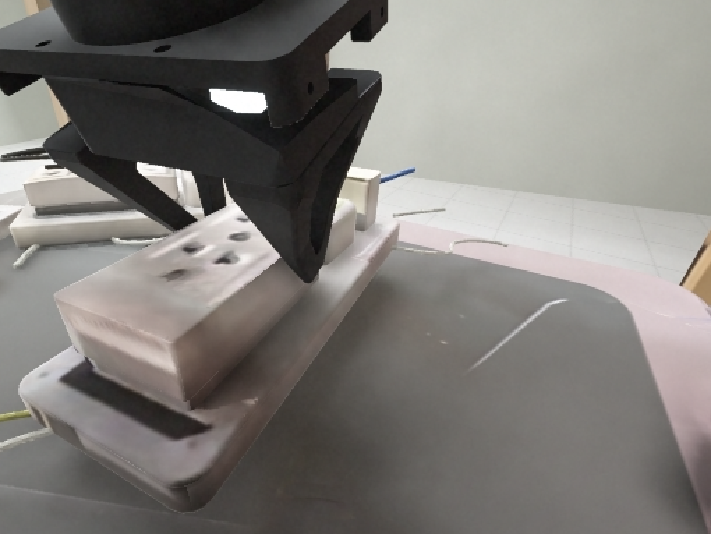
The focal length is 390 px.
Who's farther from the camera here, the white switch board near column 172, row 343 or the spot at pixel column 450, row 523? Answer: The spot at pixel column 450, row 523 is the farther one.
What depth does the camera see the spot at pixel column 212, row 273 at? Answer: The depth is 12.8 cm.
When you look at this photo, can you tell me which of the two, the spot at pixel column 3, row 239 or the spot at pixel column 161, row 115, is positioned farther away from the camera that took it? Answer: The spot at pixel column 3, row 239, it's more distant.
